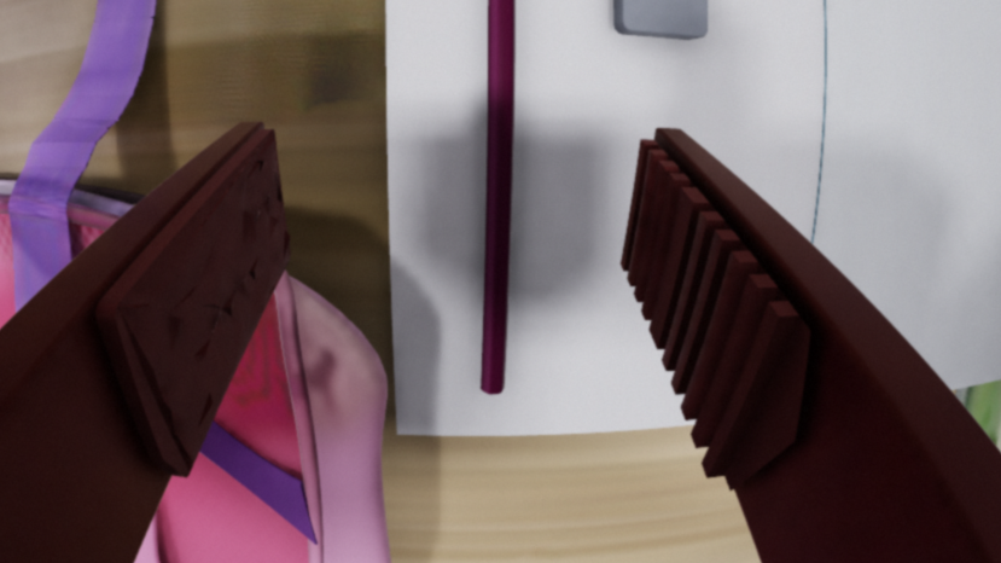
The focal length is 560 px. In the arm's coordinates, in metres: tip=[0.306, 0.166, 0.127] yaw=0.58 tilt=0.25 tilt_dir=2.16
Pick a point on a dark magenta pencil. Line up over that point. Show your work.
Dark magenta pencil: at (499, 23)
Spot straight below the gripper: (460, 139)
Gap right in the picture ≈ 0.011 m
Gap up in the picture ≈ 0.035 m
Picture right, in the arm's axes = (cos(yaw), sin(yaw)) = (cos(0.58), sin(0.58)) = (0.836, 0.548)
Picture up, in the arm's axes = (-sin(yaw), cos(yaw)) = (-0.548, 0.836)
Move = gap right * picture right + gap up * picture up = 0.011 * (0.836, 0.548) + 0.035 * (-0.548, 0.836) = (-0.010, 0.035) m
New position = tip + move = (0.306, 0.166) + (-0.010, 0.035) = (0.296, 0.201) m
Length of the move = sqrt((-0.010)^2 + 0.035^2) = 0.036 m
Already lined up (within 0.02 m)? 0.036 >= 0.02, so no
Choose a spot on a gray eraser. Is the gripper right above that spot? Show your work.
Gray eraser: at (675, 1)
Spot straight below the gripper: (460, 139)
Gap right in the picture ≈ 0.064 m
Gap up in the picture ≈ 0.044 m
Picture right, in the arm's axes = (cos(yaw), sin(yaw)) = (cos(0.58), sin(0.58)) = (0.836, 0.548)
Picture up, in the arm's axes = (-sin(yaw), cos(yaw)) = (-0.548, 0.836)
Move = gap right * picture right + gap up * picture up = 0.064 * (0.836, 0.548) + 0.044 * (-0.548, 0.836) = (0.029, 0.072) m
New position = tip + move = (0.306, 0.166) + (0.029, 0.072) = (0.335, 0.238) m
Length of the move = sqrt(0.029^2 + 0.072^2) = 0.078 m
Lined up (within 0.02 m)? 0.078 >= 0.02, so no
